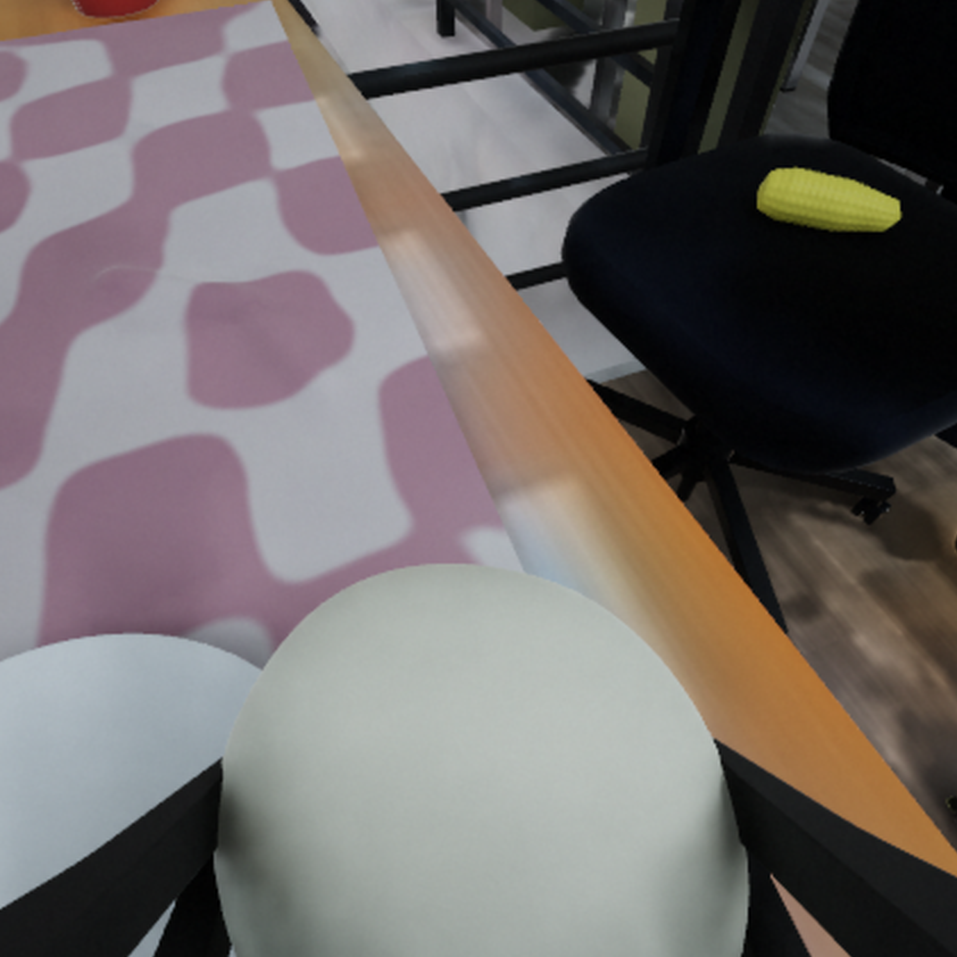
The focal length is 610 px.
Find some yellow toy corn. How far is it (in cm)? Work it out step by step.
Pixel: (792, 203)
Edges: (759, 187), (899, 219)
Span in the image = √((899 − 759)² + (219 − 187)²) = 144 px
Real span ≈ 15.7 cm
Depth = focal length × real span ÷ span in the image = 610 × 15.7 ÷ 144 = 66.5 cm
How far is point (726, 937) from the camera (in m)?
0.079
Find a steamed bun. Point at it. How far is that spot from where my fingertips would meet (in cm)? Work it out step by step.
Where the fingertips would meet: at (469, 769), depth ≈ 10.7 cm
Steamed bun: at (453, 919), depth ≈ 7.0 cm
Ahead = object depth − fingertip depth = 7.0 − 10.7 = -3.7 cm
Right of the fingertips ≈ -0.2 cm
Down from the fingertips ≈ 0.3 cm
Total distance = √(ahead² + right² + down²) = √((-3.7)² + (-0.2)² + 0.3²) = 3.7 cm
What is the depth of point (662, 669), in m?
0.096
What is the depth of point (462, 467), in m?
0.234
